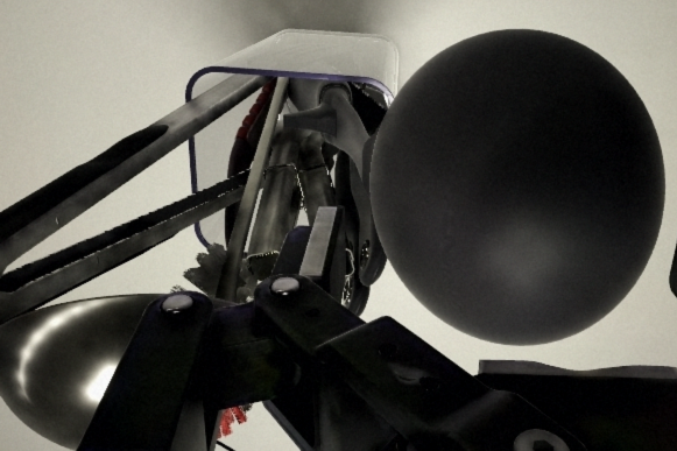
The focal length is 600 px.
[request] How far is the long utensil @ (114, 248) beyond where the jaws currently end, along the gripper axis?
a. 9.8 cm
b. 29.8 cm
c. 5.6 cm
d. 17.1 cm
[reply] c. 5.6 cm
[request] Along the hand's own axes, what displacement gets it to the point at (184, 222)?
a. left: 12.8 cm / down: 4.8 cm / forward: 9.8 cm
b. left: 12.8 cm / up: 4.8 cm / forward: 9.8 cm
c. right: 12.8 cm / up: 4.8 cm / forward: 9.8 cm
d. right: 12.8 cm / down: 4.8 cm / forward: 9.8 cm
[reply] a. left: 12.8 cm / down: 4.8 cm / forward: 9.8 cm
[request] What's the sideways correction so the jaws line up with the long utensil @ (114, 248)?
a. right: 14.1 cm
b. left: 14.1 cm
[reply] b. left: 14.1 cm
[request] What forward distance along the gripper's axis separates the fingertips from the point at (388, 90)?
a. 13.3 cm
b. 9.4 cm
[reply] a. 13.3 cm
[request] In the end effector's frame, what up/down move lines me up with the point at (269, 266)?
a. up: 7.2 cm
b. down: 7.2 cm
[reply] b. down: 7.2 cm
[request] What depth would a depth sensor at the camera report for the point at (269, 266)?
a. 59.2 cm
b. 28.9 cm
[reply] b. 28.9 cm
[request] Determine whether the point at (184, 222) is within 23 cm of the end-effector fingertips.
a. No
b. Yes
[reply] b. Yes
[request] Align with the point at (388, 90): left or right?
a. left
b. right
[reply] a. left
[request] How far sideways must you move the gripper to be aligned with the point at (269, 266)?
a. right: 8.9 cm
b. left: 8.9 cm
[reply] b. left: 8.9 cm
